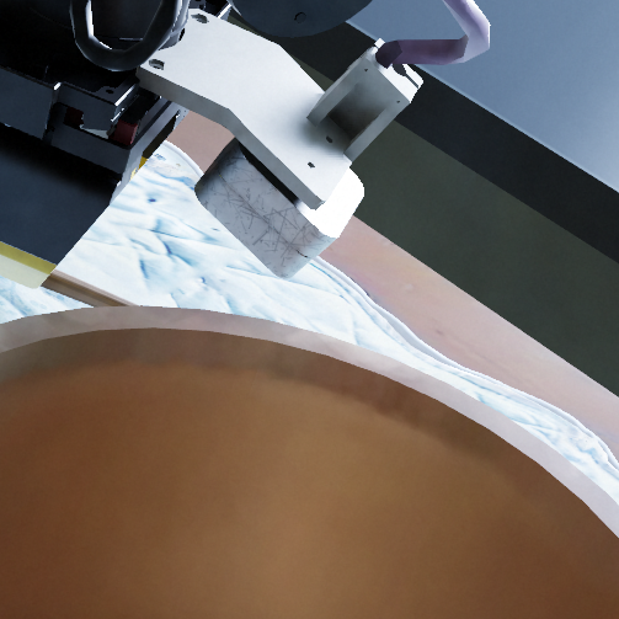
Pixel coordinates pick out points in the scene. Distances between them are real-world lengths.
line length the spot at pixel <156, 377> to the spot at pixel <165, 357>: 0.7 cm
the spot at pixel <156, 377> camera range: 57.9 cm
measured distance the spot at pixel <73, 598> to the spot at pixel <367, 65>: 18.4 cm
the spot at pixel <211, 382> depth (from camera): 58.5 cm
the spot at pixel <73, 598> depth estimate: 62.0 cm
